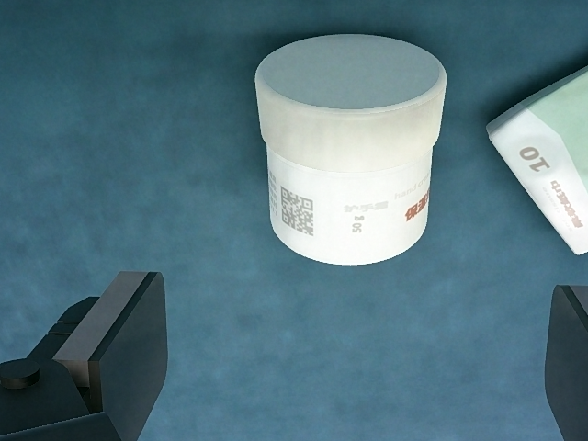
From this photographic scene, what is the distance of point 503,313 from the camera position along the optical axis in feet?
1.018

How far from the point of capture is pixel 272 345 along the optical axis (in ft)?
1.072

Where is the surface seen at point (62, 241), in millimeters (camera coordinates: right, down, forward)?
(-84, 7, 308)

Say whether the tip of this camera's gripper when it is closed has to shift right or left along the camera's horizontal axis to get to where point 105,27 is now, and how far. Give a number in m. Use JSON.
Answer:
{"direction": "left", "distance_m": 0.070}

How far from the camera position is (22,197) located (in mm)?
299

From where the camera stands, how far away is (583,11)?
9.82 inches

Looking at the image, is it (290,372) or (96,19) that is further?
(290,372)

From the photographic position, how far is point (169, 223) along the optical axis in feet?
0.986

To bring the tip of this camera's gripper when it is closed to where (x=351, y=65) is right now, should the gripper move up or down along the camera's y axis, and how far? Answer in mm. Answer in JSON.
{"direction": "up", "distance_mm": 63}

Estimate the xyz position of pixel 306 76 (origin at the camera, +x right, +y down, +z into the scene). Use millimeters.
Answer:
(3, -40, 232)

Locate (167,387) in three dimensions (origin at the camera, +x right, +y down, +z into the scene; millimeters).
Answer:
(-51, 67, 342)

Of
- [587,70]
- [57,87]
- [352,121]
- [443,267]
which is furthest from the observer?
[443,267]

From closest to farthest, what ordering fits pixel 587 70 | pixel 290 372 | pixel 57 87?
pixel 587 70 < pixel 57 87 < pixel 290 372

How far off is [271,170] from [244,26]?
0.048 metres

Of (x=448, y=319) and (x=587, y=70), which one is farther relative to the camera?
(x=448, y=319)

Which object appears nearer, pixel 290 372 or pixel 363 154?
pixel 363 154

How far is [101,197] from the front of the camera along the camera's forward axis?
29.7 cm

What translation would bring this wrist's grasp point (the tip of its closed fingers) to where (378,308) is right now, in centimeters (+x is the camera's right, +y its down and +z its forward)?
(2.1, 1.4, 16.2)

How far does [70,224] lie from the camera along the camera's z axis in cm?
30.4

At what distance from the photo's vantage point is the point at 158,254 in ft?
1.010

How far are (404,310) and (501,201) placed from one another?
56 millimetres

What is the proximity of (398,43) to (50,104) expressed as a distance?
0.379 ft

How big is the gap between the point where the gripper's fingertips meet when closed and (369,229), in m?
0.088

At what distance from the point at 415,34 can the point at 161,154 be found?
94 millimetres

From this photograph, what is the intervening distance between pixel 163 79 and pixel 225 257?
0.231 ft

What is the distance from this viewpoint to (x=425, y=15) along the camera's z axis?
0.254 m

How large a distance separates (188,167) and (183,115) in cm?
1.9
